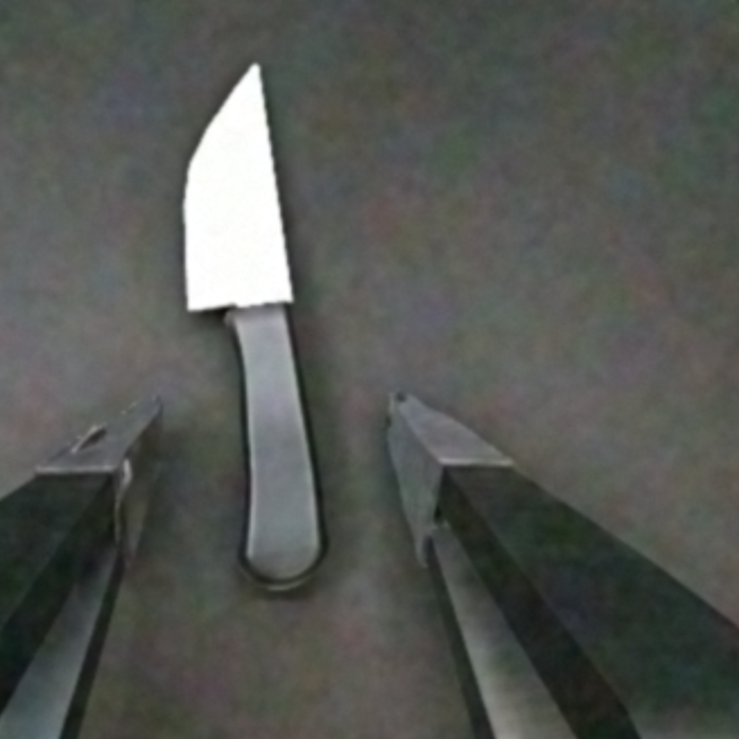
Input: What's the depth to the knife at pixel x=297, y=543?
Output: 118 millimetres
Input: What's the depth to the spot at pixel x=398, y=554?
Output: 133 millimetres
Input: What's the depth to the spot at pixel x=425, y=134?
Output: 163 millimetres
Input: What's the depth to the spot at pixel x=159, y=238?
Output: 144 millimetres
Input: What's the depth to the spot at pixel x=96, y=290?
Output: 139 millimetres
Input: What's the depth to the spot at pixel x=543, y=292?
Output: 153 millimetres
